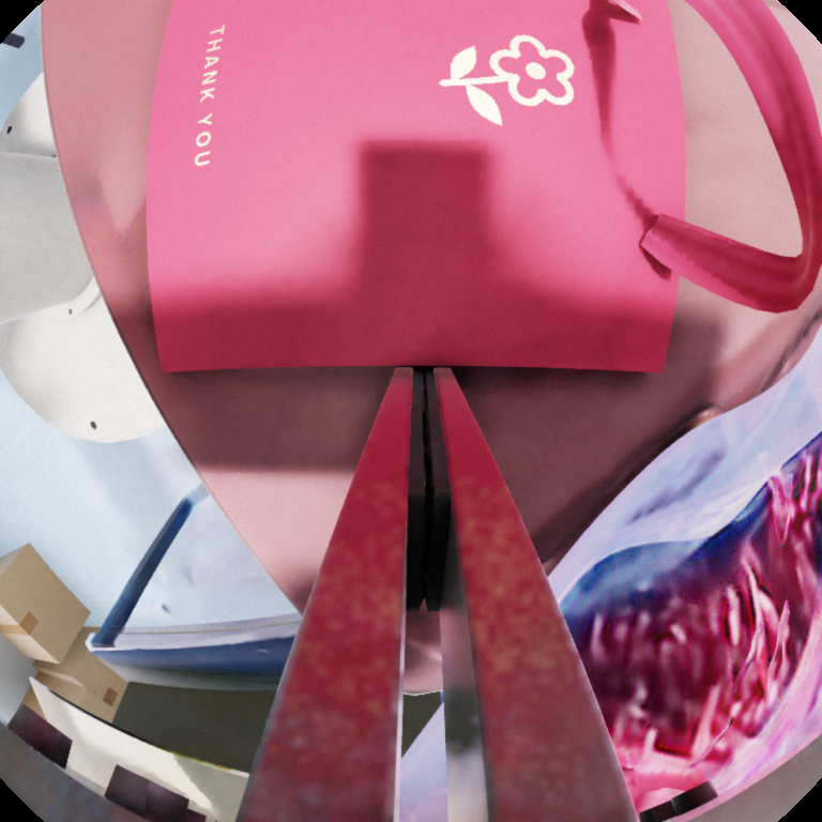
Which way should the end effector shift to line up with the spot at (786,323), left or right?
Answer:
Right.
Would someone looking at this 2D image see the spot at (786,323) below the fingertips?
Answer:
No.
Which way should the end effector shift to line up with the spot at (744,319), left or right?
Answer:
Right.
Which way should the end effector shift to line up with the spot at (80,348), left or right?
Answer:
Left.
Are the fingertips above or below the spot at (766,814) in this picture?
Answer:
Above.
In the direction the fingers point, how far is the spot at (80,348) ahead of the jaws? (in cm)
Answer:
About 22.2 centimetres.
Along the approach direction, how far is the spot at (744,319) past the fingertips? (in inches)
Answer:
About 0.2 inches.
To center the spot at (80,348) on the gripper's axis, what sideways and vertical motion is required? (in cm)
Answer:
Left by 38.0 centimetres, down by 1.5 centimetres.
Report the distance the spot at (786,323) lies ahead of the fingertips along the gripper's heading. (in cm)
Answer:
About 0.6 centimetres.
